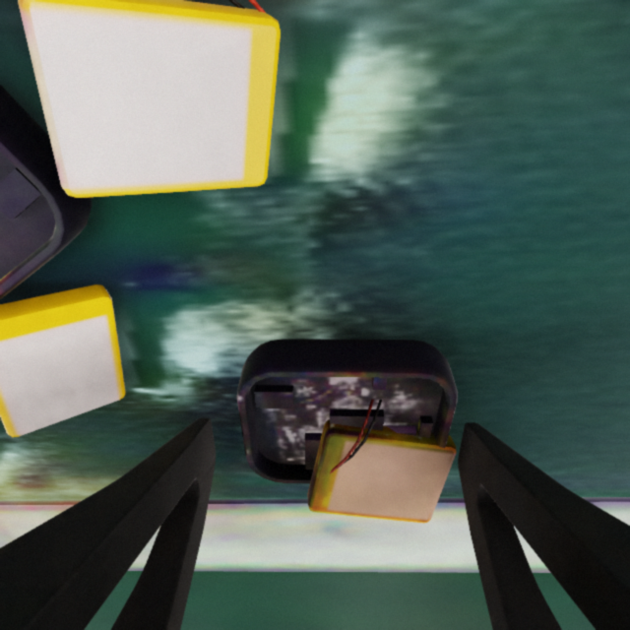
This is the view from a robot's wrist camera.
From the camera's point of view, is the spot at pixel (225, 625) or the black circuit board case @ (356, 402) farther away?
spot at pixel (225, 625)
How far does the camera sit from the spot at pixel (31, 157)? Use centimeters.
7.4
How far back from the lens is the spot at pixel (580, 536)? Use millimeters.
64
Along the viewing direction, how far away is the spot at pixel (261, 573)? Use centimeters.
18.2
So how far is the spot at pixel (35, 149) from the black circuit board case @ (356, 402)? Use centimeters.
8.2
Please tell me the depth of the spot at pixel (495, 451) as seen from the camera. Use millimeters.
92
